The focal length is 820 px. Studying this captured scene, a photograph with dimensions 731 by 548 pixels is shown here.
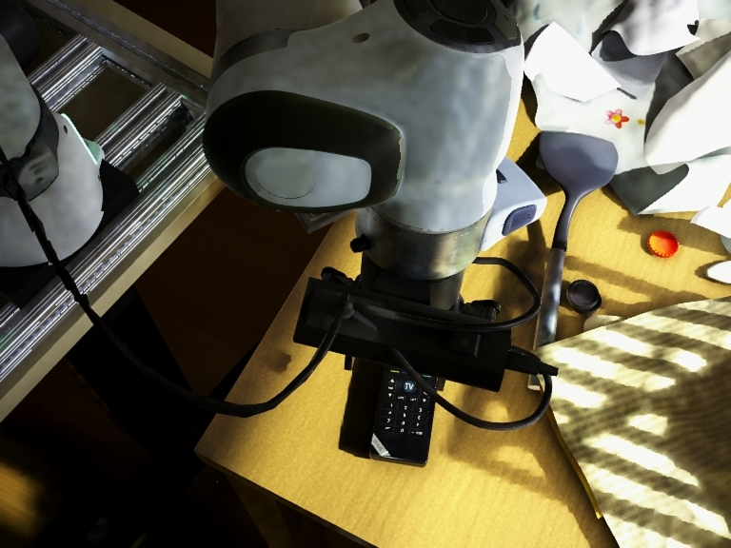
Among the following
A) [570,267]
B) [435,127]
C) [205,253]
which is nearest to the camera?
[435,127]

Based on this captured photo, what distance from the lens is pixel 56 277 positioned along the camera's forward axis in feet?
2.739

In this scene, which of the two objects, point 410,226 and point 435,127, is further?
point 410,226

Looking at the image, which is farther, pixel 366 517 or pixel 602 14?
pixel 602 14

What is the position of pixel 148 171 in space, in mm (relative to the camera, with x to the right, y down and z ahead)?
(-233, -110, 884)

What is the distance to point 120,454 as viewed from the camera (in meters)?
1.550

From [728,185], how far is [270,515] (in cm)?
64.6

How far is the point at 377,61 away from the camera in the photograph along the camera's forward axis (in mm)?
422

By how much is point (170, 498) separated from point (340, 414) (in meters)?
0.731

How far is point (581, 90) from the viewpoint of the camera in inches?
38.48

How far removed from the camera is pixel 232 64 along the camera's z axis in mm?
451

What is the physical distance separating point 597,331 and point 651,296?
94mm

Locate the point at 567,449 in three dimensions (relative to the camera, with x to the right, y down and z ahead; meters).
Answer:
(0.189, 0.164, 0.769)

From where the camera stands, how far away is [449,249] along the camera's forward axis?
1.690 feet

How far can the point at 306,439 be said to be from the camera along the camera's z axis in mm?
791

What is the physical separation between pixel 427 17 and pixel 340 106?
0.063 meters

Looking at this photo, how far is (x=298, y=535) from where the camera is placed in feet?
3.518
